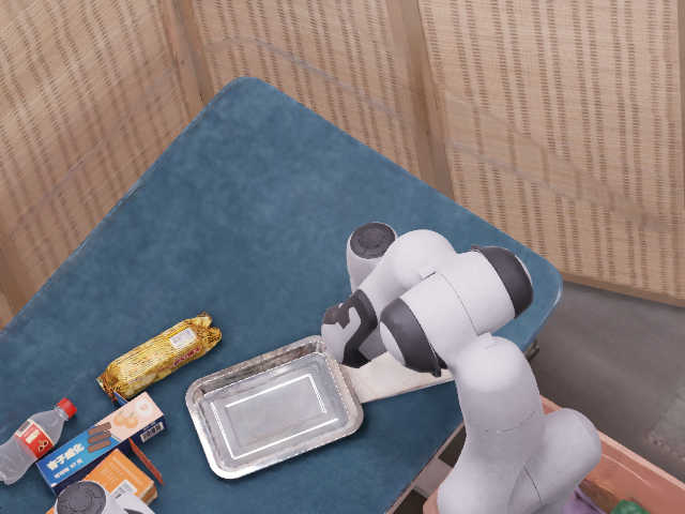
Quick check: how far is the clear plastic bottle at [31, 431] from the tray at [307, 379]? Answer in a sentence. The real-world distance between the clear plastic bottle at [31, 431] and the tray at [307, 379] is approximately 0.45 m.
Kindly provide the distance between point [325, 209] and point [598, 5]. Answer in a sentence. A string stretched from point [325, 209] to point [598, 5] would measure 0.58 m.
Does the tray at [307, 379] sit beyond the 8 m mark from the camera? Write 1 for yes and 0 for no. 0
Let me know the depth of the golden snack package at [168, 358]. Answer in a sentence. The range from the camera to the golden snack package at [168, 358] is 4.43 m.
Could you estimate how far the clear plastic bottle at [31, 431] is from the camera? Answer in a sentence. Along the camera's viewing axis, the clear plastic bottle at [31, 431] is 4.38 m out.
